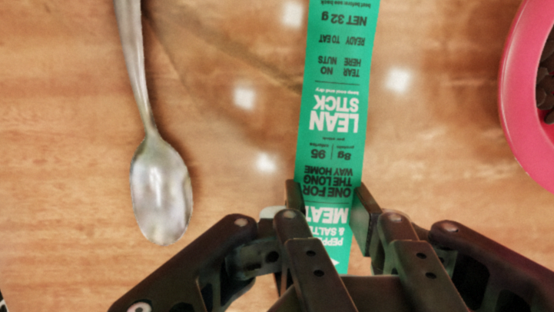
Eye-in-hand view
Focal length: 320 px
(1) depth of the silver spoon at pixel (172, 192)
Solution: 210 mm from the camera.
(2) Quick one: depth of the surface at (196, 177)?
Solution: Estimated at 212 mm.
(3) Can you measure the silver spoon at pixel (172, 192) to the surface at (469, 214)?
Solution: 199 mm or so.
